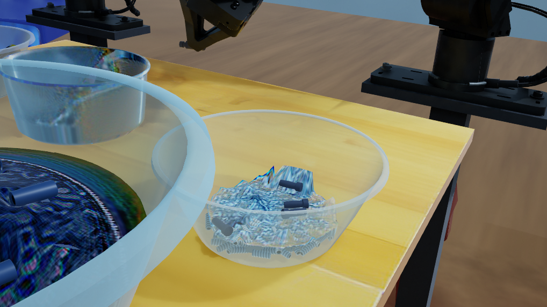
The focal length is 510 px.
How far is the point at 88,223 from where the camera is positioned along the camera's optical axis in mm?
246

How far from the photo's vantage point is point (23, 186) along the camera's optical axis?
0.849 feet

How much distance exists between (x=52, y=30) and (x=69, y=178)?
1.234 metres

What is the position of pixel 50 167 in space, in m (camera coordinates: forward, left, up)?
(0.298, 0.130, -0.008)

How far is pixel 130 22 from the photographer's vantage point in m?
0.825

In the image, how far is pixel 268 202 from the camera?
34.5cm

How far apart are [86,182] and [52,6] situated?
2.407 feet

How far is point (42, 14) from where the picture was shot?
87.0cm

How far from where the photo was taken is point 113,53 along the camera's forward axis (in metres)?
0.509

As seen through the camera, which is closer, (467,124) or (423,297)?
(467,124)

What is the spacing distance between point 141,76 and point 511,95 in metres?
0.403

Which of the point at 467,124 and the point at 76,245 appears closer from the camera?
the point at 76,245

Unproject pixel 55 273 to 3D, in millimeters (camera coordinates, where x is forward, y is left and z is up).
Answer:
(217, 92, -51)

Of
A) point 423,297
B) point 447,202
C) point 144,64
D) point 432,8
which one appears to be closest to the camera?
point 144,64

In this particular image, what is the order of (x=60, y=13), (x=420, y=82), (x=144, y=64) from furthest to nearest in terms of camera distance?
(x=60, y=13), (x=420, y=82), (x=144, y=64)

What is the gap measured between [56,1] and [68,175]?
1507 mm

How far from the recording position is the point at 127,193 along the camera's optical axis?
0.923ft

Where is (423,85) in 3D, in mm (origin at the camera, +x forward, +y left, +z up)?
(585, -175, 80)

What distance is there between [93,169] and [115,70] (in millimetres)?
236

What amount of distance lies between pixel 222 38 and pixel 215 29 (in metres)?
0.028

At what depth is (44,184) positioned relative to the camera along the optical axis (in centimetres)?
25.2

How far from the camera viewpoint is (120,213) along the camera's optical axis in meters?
0.260
